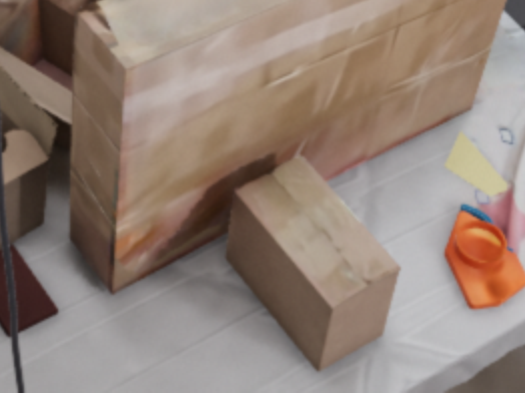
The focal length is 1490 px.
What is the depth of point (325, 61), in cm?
190.0
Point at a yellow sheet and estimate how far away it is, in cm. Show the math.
Location: (471, 157)
Endpoints: (452, 149), (497, 194)
Apparent size = √((497 - 452)² + (194 - 149)²) = 64 px
Real size ≈ 9.8 cm
Distance = focal length × real size / apparent size = 1490 × 9.8 / 64 = 228.2 cm
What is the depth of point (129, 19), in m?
1.683
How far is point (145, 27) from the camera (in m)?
1.678
